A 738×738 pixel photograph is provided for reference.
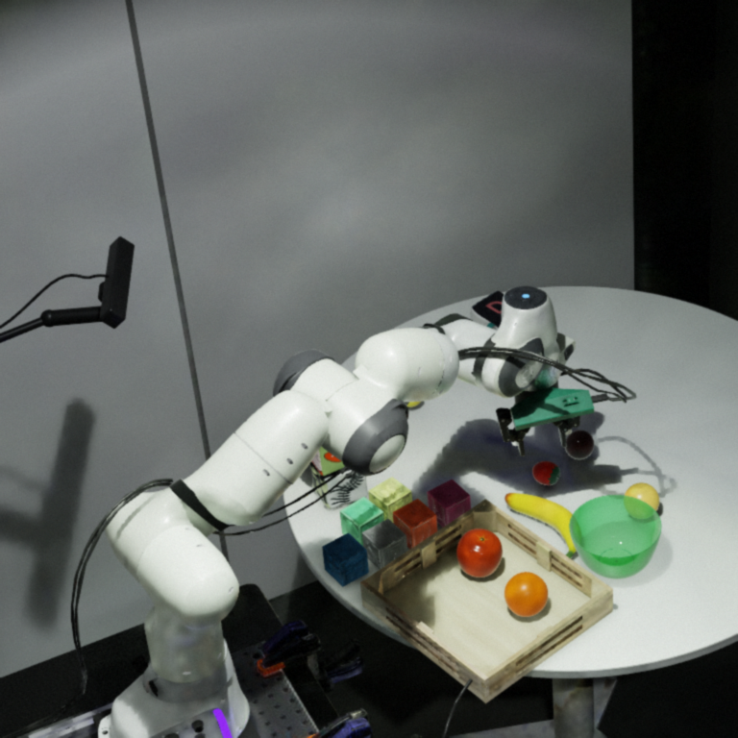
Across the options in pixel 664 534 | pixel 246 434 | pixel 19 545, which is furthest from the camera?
pixel 19 545

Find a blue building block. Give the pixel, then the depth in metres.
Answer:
(345, 565), 3.541 metres

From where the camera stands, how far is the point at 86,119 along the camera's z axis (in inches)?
145.51

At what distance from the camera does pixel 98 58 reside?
3638mm

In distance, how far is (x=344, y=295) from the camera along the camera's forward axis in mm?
4173

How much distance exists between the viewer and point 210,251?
397.1 centimetres

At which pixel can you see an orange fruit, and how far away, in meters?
[531,598], 3.429 meters

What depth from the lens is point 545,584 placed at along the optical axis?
11.334 ft

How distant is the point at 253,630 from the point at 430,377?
1.902 ft

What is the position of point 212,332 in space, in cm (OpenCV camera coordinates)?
(-29.6, -7.0, 408.1)

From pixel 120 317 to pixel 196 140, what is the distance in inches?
25.20

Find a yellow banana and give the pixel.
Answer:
[551,515]

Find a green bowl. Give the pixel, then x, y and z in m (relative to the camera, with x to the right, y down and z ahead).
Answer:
(633, 531), at (0.439, 0.270, 3.574)

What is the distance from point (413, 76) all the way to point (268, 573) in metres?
1.155

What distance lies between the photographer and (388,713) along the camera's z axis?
4.304 metres

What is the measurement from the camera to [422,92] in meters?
3.978

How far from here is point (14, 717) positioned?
3360 millimetres

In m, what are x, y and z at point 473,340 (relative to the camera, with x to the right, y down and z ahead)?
(0.165, -0.045, 3.411)

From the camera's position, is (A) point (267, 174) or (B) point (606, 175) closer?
(A) point (267, 174)

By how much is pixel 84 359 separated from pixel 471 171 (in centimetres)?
82.3

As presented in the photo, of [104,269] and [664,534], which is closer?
[664,534]
